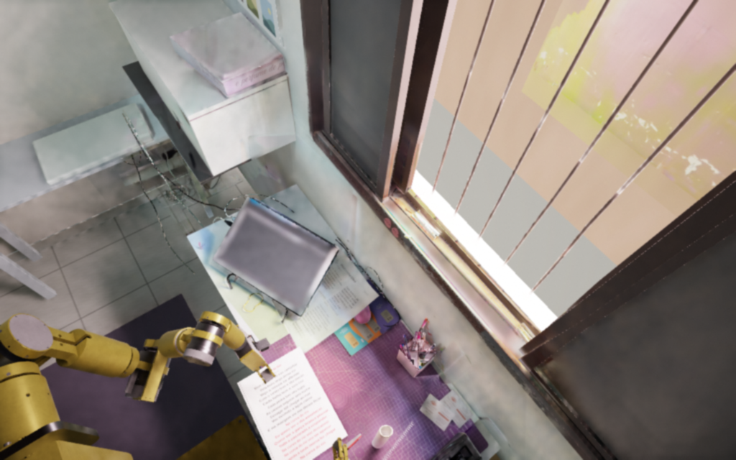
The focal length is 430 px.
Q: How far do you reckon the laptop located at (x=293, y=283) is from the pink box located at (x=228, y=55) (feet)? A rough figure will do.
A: 2
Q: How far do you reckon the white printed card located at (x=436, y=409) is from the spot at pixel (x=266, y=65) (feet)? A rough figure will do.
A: 4
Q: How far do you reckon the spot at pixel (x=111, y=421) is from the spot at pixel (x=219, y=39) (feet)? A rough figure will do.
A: 5
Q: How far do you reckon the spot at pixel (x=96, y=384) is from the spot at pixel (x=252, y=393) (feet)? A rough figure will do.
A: 4
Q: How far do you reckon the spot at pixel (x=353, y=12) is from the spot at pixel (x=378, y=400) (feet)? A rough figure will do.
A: 3
